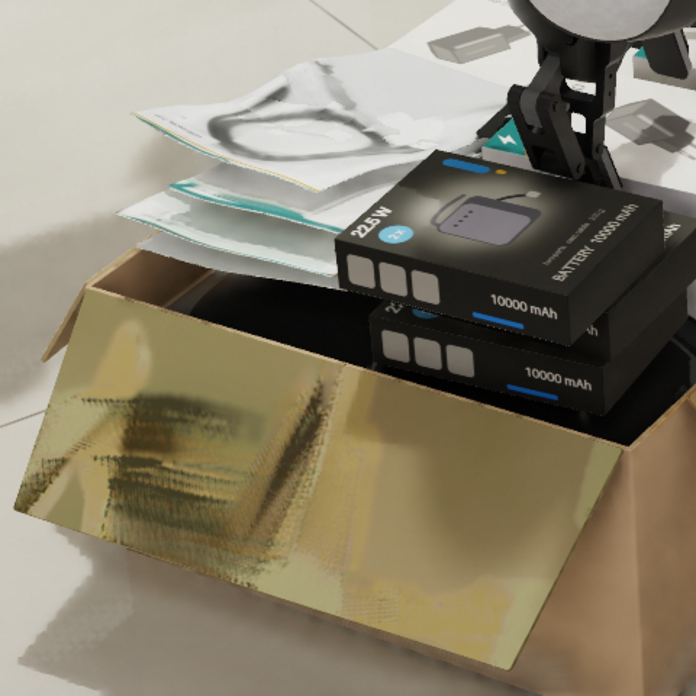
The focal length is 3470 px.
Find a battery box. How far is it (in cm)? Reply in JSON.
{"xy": [456, 219], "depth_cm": 169.5}
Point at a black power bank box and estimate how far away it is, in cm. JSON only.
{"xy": [554, 379], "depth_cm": 169.8}
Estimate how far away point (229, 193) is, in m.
1.786
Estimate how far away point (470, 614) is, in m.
1.675
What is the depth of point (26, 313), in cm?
214.0
